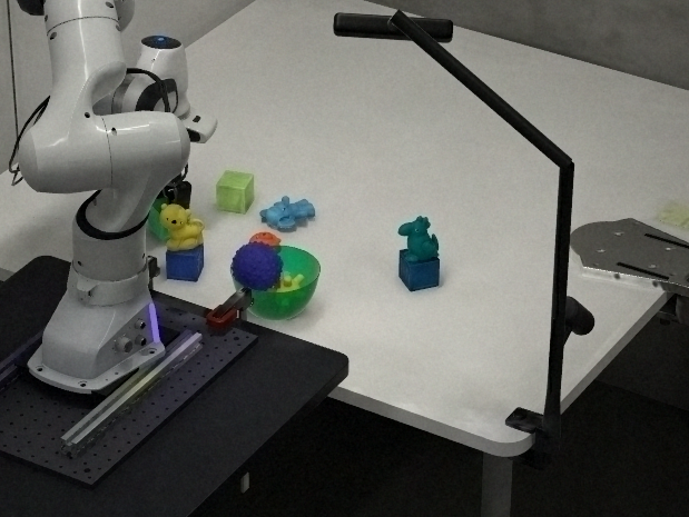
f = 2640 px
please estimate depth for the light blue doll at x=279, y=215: 4.66 m
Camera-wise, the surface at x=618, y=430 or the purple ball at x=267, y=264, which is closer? the purple ball at x=267, y=264
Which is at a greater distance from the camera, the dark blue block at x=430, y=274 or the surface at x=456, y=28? the surface at x=456, y=28
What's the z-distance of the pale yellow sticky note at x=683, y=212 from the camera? 4.72 m
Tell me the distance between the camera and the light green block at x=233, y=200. 4.71 m
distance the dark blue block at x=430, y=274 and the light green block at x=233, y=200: 0.42 m
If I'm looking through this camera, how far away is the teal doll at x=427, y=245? 4.47 m
